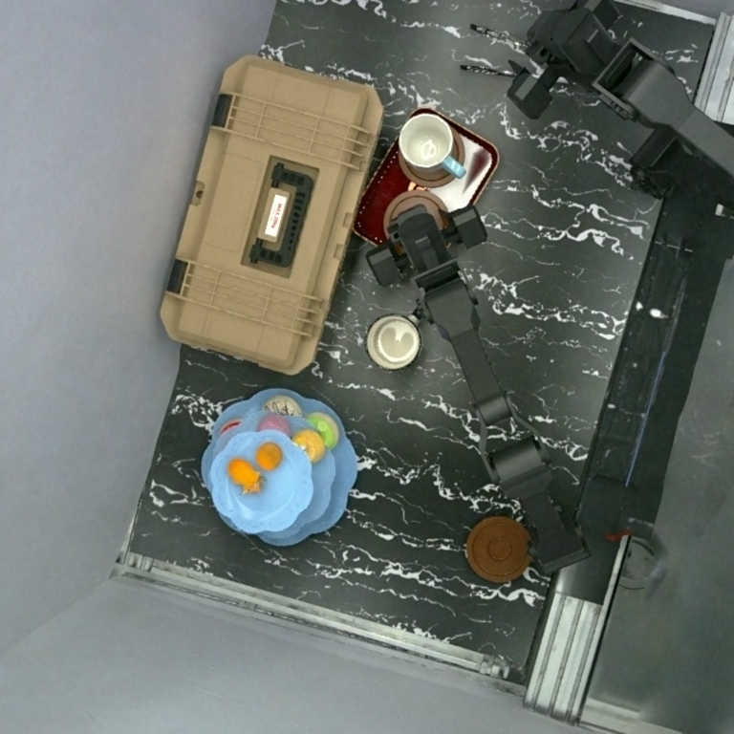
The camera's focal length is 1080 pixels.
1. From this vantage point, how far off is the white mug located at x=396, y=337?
1.79 metres from the camera.
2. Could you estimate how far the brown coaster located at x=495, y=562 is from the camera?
The brown coaster located at x=495, y=562 sits about 1.79 metres away.
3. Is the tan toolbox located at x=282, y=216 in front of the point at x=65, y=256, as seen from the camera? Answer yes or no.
No
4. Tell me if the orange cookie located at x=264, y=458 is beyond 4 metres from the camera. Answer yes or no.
No
